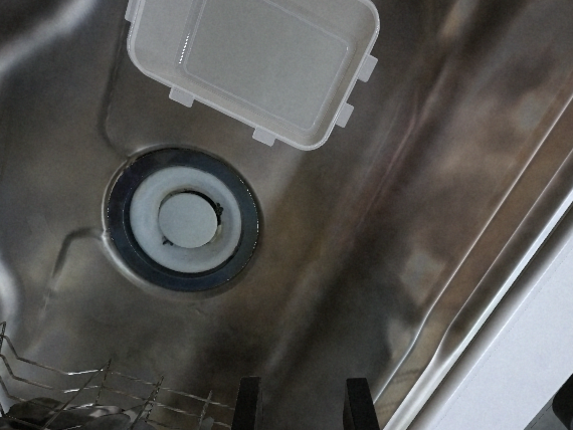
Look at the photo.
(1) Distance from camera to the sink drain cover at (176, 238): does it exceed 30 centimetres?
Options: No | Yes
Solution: Yes
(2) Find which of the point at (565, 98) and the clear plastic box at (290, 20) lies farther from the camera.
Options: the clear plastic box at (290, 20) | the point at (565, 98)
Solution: the clear plastic box at (290, 20)
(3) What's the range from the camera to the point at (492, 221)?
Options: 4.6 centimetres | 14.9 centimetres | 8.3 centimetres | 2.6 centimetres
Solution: 14.9 centimetres
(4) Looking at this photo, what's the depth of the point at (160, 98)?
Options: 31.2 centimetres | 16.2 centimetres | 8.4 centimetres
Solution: 31.2 centimetres
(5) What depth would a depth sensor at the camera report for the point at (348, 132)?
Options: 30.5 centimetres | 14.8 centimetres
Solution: 30.5 centimetres
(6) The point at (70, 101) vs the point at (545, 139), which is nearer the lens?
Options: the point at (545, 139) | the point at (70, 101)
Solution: the point at (545, 139)
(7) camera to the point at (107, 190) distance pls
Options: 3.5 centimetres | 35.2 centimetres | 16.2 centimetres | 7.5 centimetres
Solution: 35.2 centimetres
